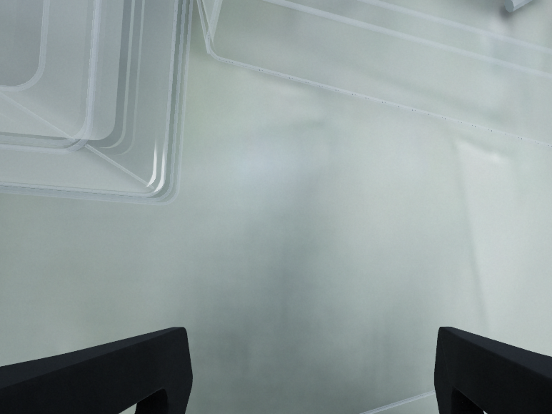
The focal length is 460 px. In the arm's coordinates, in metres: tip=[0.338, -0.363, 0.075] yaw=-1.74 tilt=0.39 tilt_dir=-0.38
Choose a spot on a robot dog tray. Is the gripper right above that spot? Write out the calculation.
Robot dog tray: pixel (241, 31)
Spot straight below the gripper: (304, 314)
Gap right in the picture ≈ -0.024 m
Gap up in the picture ≈ 0.107 m
Picture right, in the arm's axes = (cos(yaw), sin(yaw)) = (cos(-1.74), sin(-1.74)) = (-0.168, -0.986)
Picture up, in the arm's axes = (-sin(yaw), cos(yaw)) = (0.986, -0.168)
Move = gap right × picture right + gap up × picture up = -0.024 × (-0.168, -0.986) + 0.107 × (0.986, -0.168) = (0.110, 0.006) m
New position = tip + move = (0.338, -0.363) + (0.110, 0.006) = (0.448, -0.357) m
Distance to move = √(0.110² + 0.006²) = 0.110 m
Lined up (within 0.02 m)? 0.110 ≥ 0.02, so no
